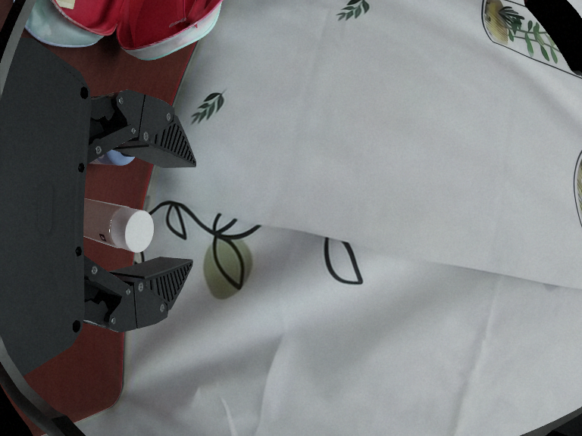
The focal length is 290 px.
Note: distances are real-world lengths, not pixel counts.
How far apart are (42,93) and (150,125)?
8.5cm

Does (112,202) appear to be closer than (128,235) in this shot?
No

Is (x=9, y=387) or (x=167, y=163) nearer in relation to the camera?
(x=9, y=387)

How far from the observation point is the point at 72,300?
0.064 m

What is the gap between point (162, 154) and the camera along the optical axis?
15.4cm

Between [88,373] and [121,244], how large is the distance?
0.243 meters

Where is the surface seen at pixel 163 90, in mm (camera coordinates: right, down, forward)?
(-188, -188, 371)

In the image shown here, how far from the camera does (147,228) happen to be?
0.224 metres

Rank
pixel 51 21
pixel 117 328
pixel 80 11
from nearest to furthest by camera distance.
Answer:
pixel 117 328
pixel 51 21
pixel 80 11

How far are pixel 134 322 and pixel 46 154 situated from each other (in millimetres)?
94

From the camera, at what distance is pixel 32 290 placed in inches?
1.95

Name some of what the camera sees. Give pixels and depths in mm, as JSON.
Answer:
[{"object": "clear bottle", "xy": [102, 220], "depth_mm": 206}]

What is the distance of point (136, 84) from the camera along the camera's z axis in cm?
31.8

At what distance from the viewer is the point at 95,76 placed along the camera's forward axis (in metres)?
0.252

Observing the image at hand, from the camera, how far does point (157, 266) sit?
16.2cm

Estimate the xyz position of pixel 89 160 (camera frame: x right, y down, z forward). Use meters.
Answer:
(-0.074, -0.021, 0.087)

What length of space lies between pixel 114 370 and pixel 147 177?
0.292 metres

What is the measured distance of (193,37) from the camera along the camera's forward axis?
0.800 feet
